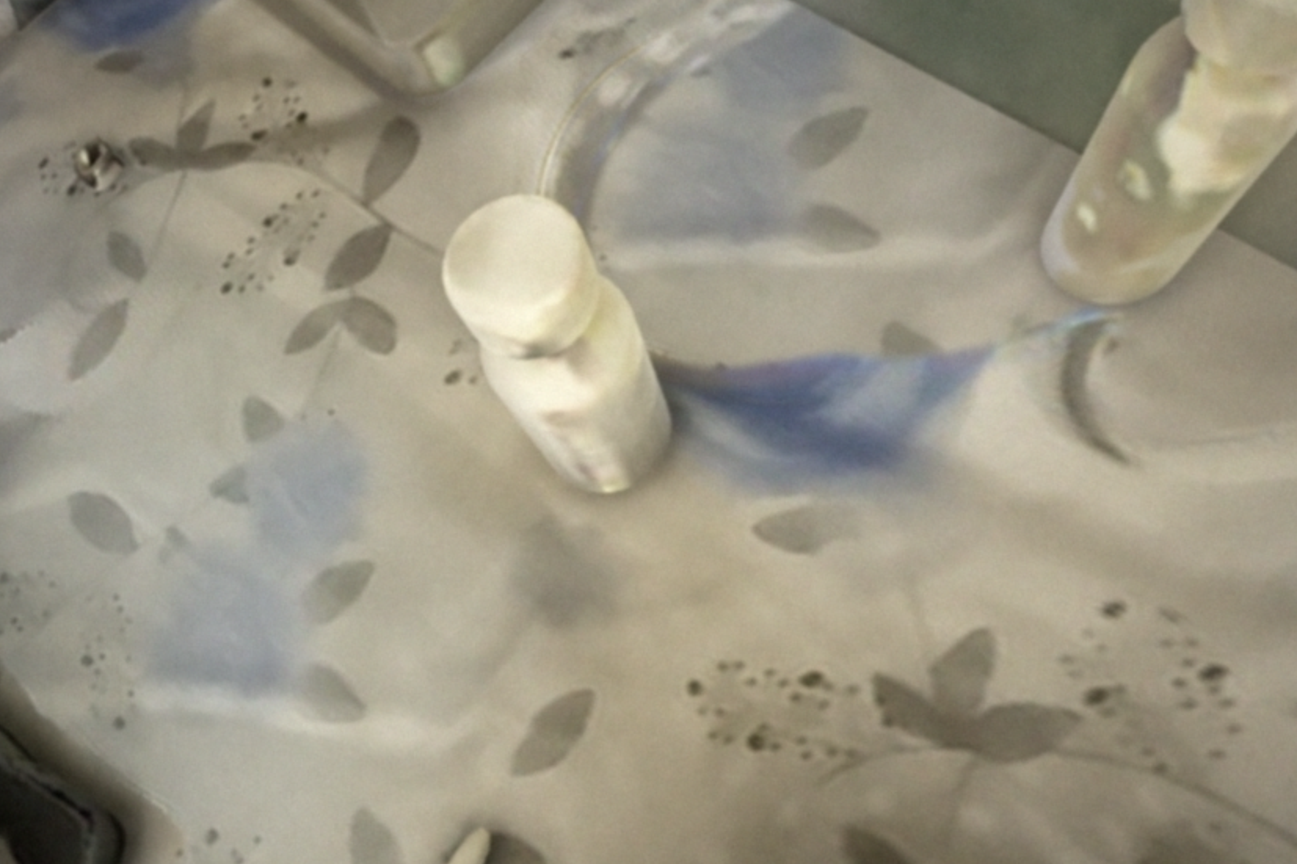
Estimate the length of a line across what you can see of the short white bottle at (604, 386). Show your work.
Physical size ≈ 3.7 cm
Edges: (526, 431), (650, 360)
Size in the image = √((650 - 526)² + (431 - 360)²) = 143 px
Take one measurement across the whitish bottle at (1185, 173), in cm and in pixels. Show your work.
Physical size ≈ 3.5 cm
Edges: (1097, 127), (1237, 200)
Size in the image = √((1237 - 1097)² + (200 - 127)²) = 158 px
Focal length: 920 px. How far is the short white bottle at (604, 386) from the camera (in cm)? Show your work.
Distance = focal length · physical size / size in the image = 920 · 3.7 / 143 = 23.8 cm
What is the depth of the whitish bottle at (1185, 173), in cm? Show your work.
Distance = focal length · physical size / size in the image = 920 · 3.5 / 158 = 20.4 cm
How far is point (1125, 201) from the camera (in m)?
0.216
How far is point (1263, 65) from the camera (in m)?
0.170
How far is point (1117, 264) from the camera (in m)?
0.237
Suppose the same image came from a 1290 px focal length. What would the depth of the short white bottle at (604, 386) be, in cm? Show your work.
Distance = focal length · physical size / size in the image = 1290 · 3.7 / 143 = 33.4 cm
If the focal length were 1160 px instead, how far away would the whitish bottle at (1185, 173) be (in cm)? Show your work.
Distance = focal length · physical size / size in the image = 1160 · 3.5 / 158 = 25.7 cm
